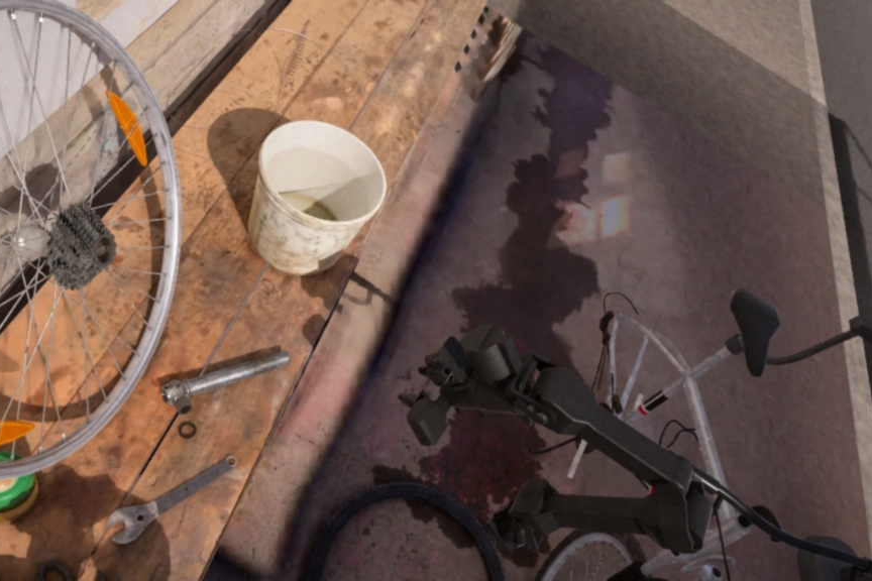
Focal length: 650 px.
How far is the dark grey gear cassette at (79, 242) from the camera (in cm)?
80.3
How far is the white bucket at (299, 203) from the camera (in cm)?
120.2
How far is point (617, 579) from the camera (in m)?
1.615
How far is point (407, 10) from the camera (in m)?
1.803
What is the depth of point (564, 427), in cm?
84.0
